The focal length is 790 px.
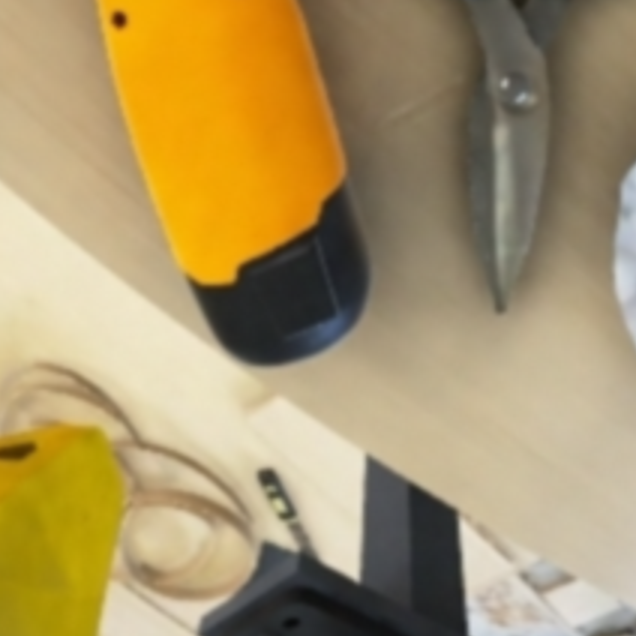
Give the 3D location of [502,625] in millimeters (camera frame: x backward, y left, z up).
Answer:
(-1554, -362, -658)

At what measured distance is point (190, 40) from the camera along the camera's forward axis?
0.171 meters

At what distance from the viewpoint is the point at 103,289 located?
3.667 feet

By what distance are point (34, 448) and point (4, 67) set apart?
0.559 feet

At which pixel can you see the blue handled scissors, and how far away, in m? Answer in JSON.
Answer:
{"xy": [508, 31], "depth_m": 0.195}

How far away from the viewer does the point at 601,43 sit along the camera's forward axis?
20.2 cm

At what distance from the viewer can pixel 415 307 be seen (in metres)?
0.254

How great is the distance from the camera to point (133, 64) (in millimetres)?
178

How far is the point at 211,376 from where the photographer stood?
3.873 ft

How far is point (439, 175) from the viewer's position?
0.751ft

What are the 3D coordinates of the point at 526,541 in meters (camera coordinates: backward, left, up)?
(-0.312, -0.083, -0.095)

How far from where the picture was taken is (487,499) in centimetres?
29.9
